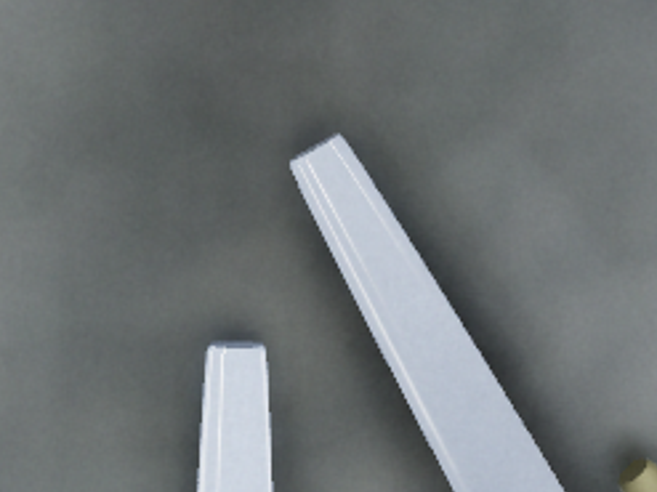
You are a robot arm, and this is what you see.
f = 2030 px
Report the depth value at the white plastic utensil at (x=400, y=312). Round it.

0.21 metres.

Report the depth value at the surface at (x=11, y=363). Round it.

0.22 metres.

Report the depth value at the surface at (x=94, y=110). Round it.

0.21 metres.

Report the depth value at the surface at (x=570, y=253). Round it.

0.22 metres.

